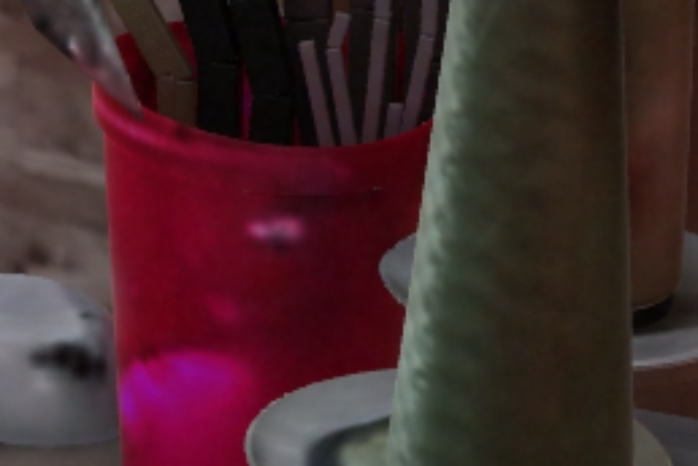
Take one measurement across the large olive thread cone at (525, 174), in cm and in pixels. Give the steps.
Physical size ≈ 5.7 cm
Endpoints: (425, 174), (626, 174)
Size in the image = 626 - 425 = 201 px
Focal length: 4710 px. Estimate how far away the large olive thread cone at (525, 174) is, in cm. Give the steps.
Distance from the camera = focal length · physical size / size in the image = 4710 · 5.7 / 201 = 133.6 cm
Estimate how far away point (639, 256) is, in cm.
142.5
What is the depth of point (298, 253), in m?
1.47
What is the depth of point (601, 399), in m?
1.30
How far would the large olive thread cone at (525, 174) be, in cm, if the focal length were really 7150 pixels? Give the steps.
Distance from the camera = focal length · physical size / size in the image = 7150 · 5.7 / 201 = 202.8 cm
